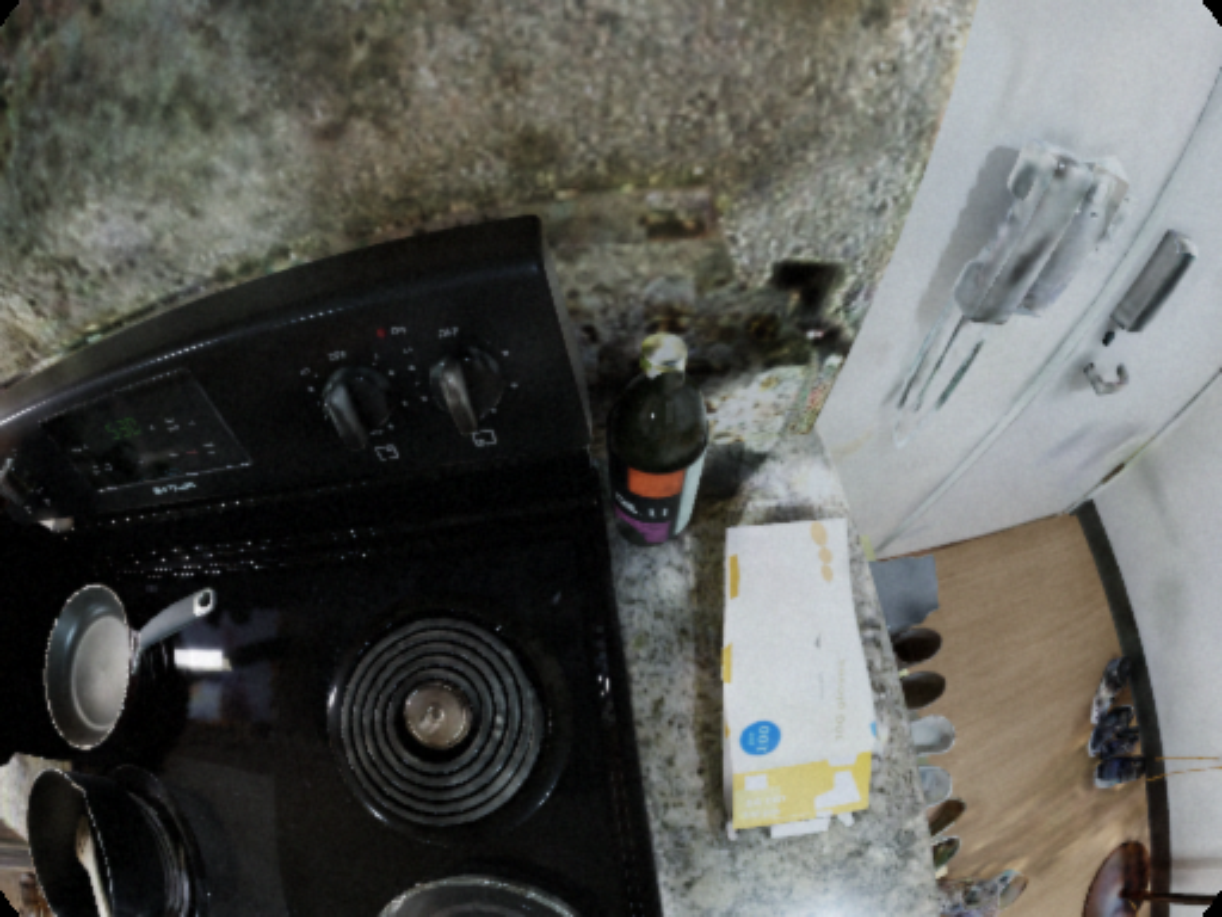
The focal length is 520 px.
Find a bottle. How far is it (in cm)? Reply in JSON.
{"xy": [667, 442], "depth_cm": 38.1}
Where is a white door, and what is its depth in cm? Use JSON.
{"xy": [1132, 380], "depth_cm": 65.9}
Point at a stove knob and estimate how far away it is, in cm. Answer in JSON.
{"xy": [466, 371], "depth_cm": 28.9}
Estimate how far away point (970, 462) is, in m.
0.849
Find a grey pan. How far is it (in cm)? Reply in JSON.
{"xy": [94, 684], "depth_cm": 36.8}
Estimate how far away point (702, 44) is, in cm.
21.8
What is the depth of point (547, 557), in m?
0.481
